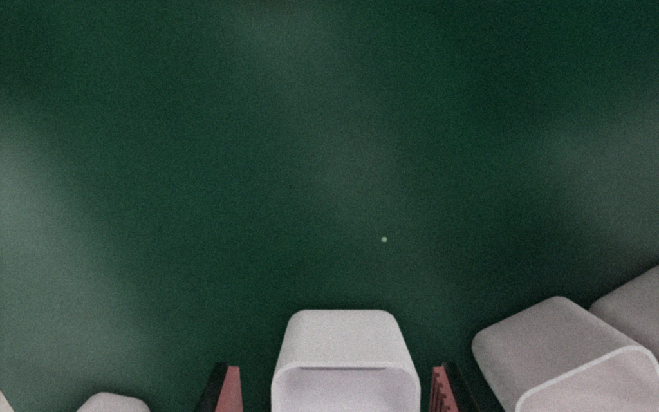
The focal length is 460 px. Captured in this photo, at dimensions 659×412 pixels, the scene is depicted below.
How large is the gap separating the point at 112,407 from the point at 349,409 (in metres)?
0.091

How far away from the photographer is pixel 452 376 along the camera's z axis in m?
0.128

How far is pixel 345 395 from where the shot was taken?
16.2 cm

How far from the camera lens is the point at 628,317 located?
0.512 ft

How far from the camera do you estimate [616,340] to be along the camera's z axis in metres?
0.135

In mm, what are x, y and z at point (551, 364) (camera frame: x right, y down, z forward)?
(67, 48, 139)

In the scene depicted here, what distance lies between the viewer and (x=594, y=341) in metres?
0.139

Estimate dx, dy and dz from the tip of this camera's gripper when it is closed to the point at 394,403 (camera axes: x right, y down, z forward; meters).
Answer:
(0.020, 0.013, 0.014)

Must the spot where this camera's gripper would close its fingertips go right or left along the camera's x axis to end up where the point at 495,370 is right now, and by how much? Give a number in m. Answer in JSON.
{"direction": "right", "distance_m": 0.053}

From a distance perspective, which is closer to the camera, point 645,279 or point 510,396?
point 510,396

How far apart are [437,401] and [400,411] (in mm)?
24

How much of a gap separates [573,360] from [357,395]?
0.071 meters

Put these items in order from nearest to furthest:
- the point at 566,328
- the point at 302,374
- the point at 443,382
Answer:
the point at 443,382 → the point at 566,328 → the point at 302,374

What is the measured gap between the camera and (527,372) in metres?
0.140

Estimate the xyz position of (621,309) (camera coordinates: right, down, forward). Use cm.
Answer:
(10.4, 3.7, 16.1)

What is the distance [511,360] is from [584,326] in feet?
0.086

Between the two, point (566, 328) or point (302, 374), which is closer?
point (566, 328)

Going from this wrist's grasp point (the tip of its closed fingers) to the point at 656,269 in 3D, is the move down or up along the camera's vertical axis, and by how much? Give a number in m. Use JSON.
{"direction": "up", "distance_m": 0.030}

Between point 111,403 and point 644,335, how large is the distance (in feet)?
0.623

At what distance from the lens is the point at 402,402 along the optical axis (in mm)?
152

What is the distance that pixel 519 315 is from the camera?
0.173 metres

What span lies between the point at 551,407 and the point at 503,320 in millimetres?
33

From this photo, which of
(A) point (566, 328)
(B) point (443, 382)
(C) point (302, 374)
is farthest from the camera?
(C) point (302, 374)

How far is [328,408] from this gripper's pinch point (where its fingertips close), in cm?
1.9

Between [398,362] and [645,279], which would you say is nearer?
[398,362]

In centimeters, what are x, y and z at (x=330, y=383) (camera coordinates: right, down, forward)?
(0.0, 6.6, 17.0)

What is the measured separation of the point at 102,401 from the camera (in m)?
0.175
